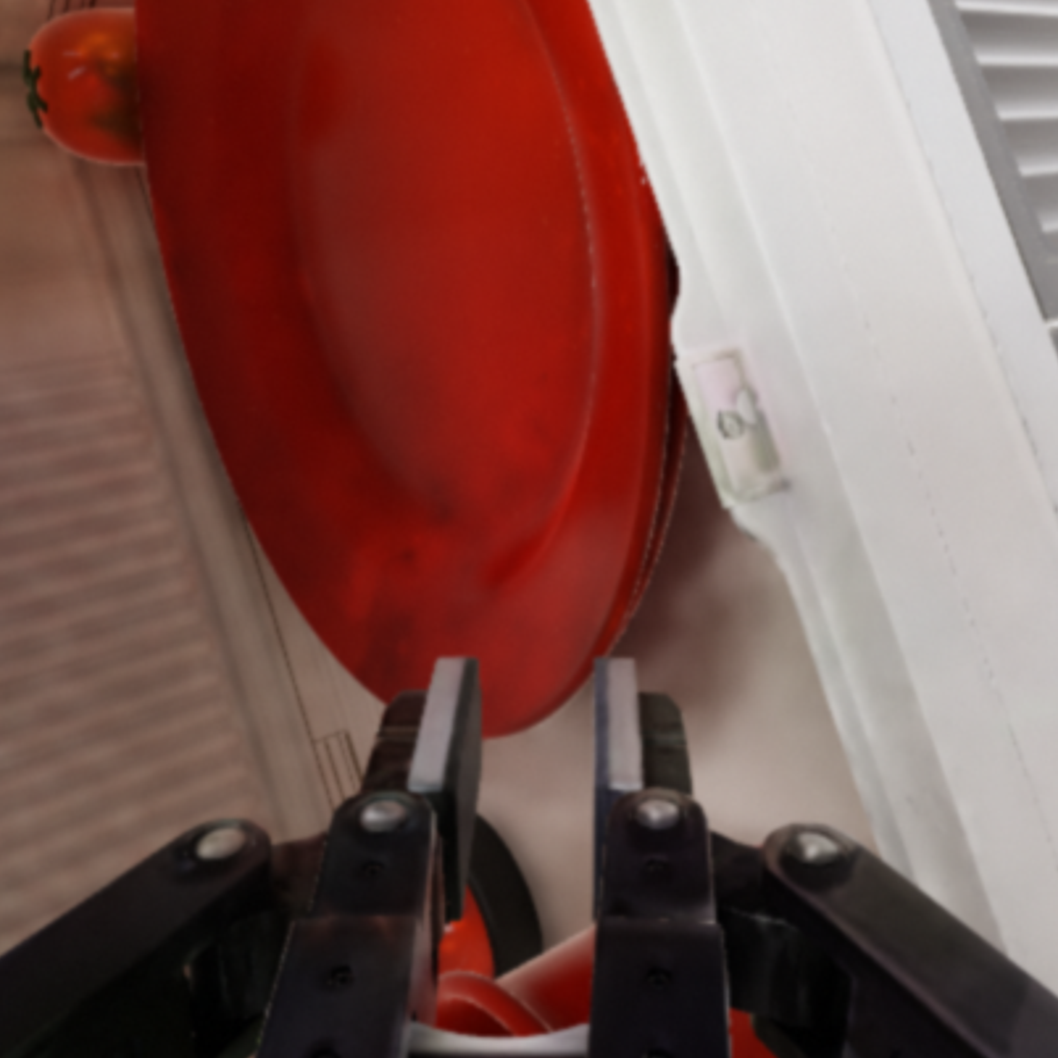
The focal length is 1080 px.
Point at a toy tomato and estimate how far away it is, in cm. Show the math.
Pixel: (67, 72)
Endpoints: (75, 11), (86, 157)
Apparent size = sqrt((86 - 75)^2 + (157 - 11)^2) = 146 px
Physical size ≈ 4.7 cm
Distance from the camera = focal length * physical size / apparent size = 1080 * 4.7 / 146 = 34.8 cm
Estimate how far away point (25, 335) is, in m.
0.379
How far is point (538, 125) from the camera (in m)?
0.236
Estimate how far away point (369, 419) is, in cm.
34.2
